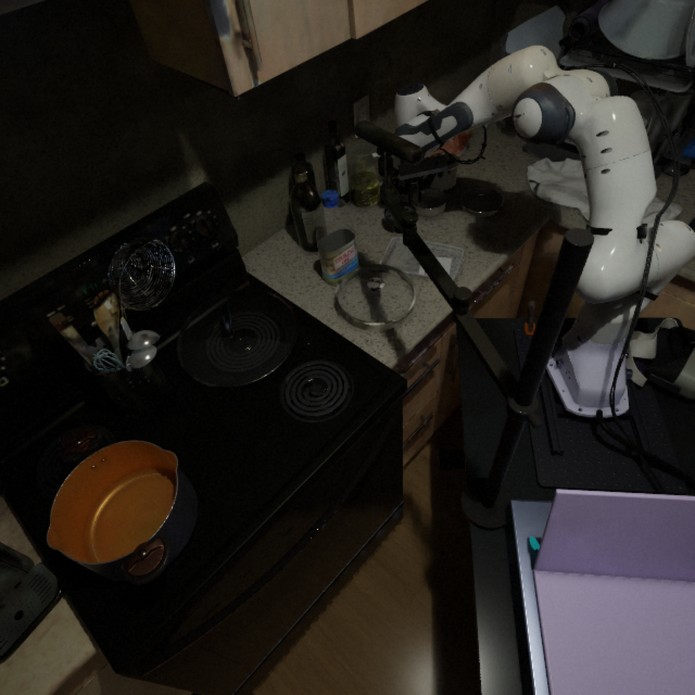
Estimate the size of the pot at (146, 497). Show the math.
Real size ≈ 25.2 cm
Edges: (57, 491), (194, 528)
Size in the image = √((194 − 57)² + (528 − 491)²) = 142 px
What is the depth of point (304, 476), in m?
1.004
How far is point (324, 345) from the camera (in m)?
1.221
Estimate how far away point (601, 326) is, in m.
1.041
